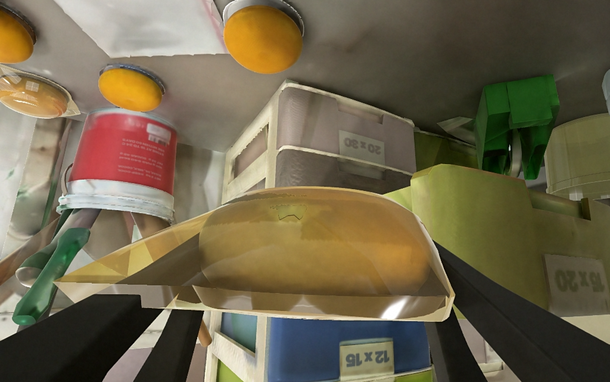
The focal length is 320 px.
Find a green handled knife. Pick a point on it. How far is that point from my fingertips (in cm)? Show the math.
Where the fingertips would meet: pixel (314, 247), depth ≈ 11.7 cm
Green handled knife: pixel (64, 255), depth ≈ 40.7 cm
Ahead = object depth - fingertip depth = 40.7 - 11.7 = 29.0 cm
Right of the fingertips ≈ -31.0 cm
Down from the fingertips ≈ 6.2 cm
Distance = sqrt(ahead^2 + right^2 + down^2) = sqrt(29.0^2 + (-31.0)^2 + 6.2^2) = 42.9 cm
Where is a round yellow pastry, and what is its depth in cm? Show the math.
Position in the image: (261, 29)
Opposite edges: (223, 37), (302, 37)
Apparent size = 302 - 223 = 79 px
True size ≈ 8.4 cm
Depth = focal length * true size / apparent size = 320 * 8.4 / 79 = 34.0 cm
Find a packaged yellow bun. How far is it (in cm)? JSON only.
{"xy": [224, 255], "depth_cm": 7.7}
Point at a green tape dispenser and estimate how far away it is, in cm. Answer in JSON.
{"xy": [512, 117], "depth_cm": 43.9}
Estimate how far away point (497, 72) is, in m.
0.436
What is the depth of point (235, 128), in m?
0.618
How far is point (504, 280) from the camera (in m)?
0.193
